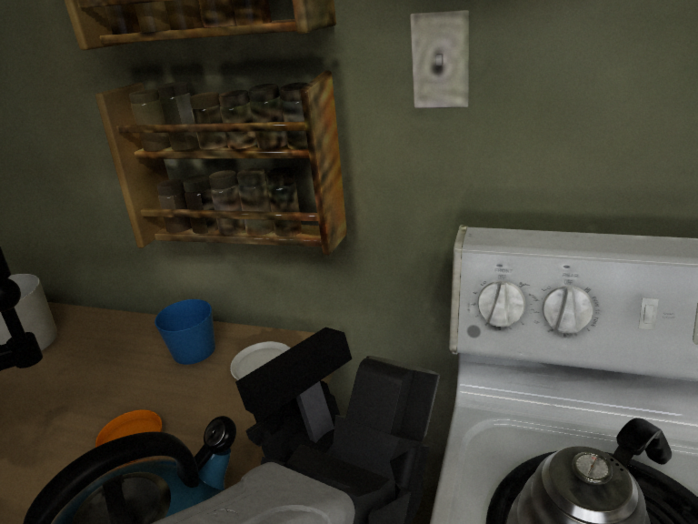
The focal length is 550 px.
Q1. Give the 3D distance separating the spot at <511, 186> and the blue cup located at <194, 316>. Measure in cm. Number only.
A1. 56.2

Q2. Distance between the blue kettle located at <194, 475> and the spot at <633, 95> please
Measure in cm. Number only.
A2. 63.7

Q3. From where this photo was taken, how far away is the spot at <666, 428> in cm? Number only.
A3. 67.6

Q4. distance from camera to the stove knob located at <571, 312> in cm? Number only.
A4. 59.4

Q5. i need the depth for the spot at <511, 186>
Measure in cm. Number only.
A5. 72.5

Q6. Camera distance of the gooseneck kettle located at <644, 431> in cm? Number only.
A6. 53.7

